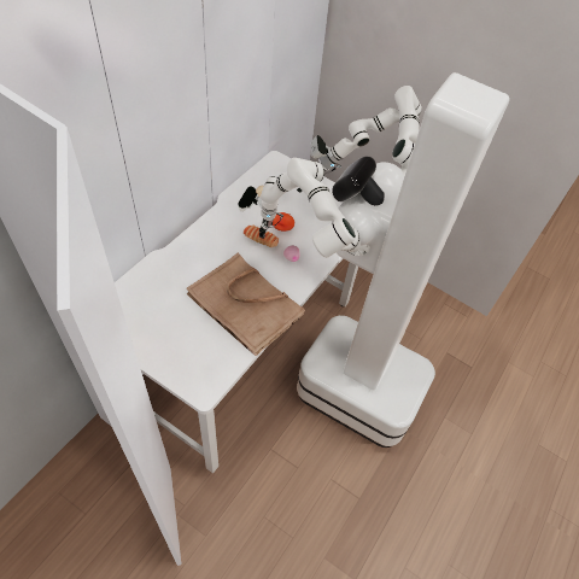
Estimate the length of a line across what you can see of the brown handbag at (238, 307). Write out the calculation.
True size ≈ 25.4 cm
Endpoints: (222, 326), (265, 278)
Size in pixels = sqrt((265 - 222)^2 + (326 - 278)^2) = 64 px
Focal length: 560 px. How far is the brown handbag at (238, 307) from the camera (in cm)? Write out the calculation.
Depth = focal length * true size / size in pixels = 560 * 25.4 / 64 = 222.2 cm
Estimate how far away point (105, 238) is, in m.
1.892
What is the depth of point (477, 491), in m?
2.547
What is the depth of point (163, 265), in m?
2.135
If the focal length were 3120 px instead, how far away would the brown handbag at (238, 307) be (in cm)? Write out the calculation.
Depth = focal length * true size / size in pixels = 3120 * 25.4 / 64 = 1238.2 cm
